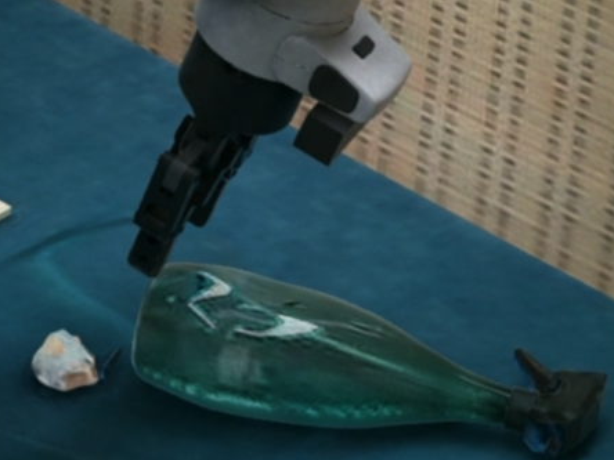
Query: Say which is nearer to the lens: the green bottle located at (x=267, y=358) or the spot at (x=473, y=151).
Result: The green bottle located at (x=267, y=358)
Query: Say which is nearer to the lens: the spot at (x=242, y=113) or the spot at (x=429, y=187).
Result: The spot at (x=242, y=113)
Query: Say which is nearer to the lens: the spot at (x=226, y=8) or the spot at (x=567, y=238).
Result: The spot at (x=226, y=8)
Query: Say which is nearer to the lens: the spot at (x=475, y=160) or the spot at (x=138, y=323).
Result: The spot at (x=138, y=323)
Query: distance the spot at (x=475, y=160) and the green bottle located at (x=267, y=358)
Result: 0.66 m
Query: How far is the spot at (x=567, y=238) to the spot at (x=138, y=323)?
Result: 0.65 m
